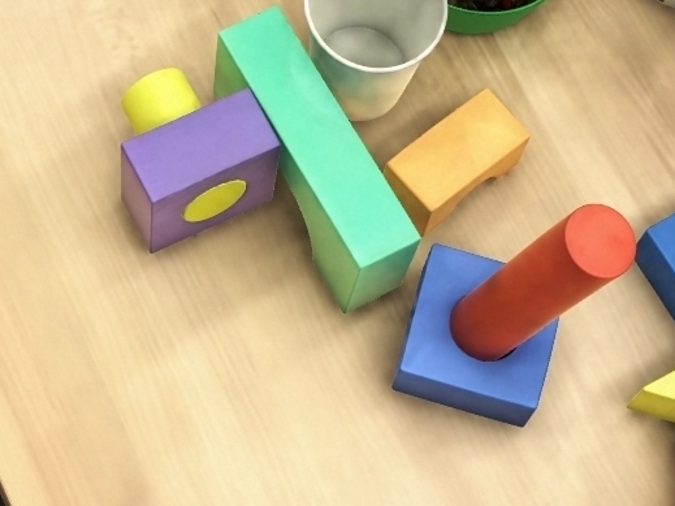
[request] 200 centimetres — is the red cylinder block at (550, 284) closer than that to the camera?
1) No
2) Yes
[reply] 2) Yes
[request] the depth at the long green block at (351, 207)?
1) 50 centimetres
2) 96 centimetres
[reply] 2) 96 centimetres
[request] How far are the point at (20, 220) and the blue block at (428, 337) from each other?
1) 38 centimetres
2) 23 centimetres
3) 14 centimetres
4) 9 centimetres
[reply] 2) 23 centimetres
[request] How far off is the long green block at (351, 207) from the purple block at (242, 150)?
1) 32 centimetres
2) 11 centimetres
3) 6 centimetres
4) 19 centimetres
[reply] 3) 6 centimetres
[request] what depth is the blue block at (428, 337) at
1) 48 centimetres
2) 98 centimetres
3) 202 centimetres
[reply] 2) 98 centimetres
